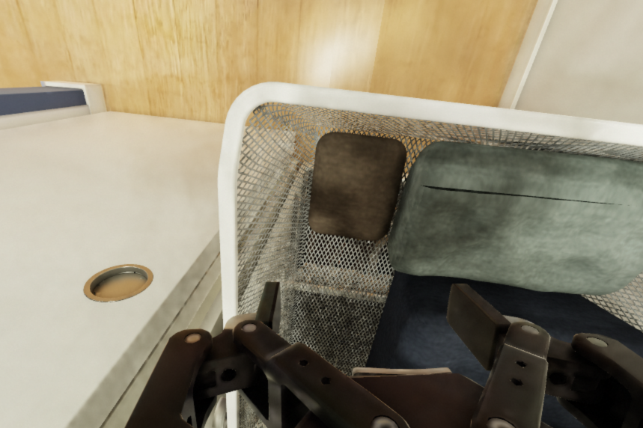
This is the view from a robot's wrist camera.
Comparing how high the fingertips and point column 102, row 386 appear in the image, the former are higher.
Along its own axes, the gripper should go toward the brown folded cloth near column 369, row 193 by 33 mm to the right and 32 mm up.
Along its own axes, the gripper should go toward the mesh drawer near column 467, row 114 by 66 mm to the right and 93 mm up.
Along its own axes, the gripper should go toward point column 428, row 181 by 74 mm to the right and 47 mm up.
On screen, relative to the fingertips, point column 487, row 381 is lower.
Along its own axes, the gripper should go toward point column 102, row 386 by 177 mm to the left and 91 mm down.
